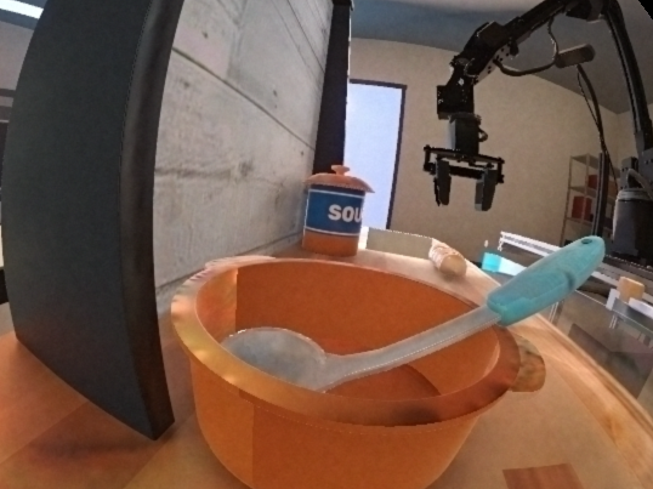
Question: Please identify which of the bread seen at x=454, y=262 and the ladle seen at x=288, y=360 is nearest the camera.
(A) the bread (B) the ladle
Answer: B

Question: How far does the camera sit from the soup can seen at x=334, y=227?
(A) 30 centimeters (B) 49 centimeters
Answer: A

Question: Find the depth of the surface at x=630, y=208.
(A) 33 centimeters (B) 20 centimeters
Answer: B

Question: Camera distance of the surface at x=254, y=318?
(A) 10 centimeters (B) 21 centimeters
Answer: A

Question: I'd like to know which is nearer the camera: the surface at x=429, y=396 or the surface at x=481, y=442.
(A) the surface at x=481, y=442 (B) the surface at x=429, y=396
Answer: A

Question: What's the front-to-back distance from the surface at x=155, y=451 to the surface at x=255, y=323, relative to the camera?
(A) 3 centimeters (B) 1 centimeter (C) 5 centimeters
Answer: C

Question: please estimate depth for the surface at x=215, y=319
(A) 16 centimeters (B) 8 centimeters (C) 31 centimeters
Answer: B

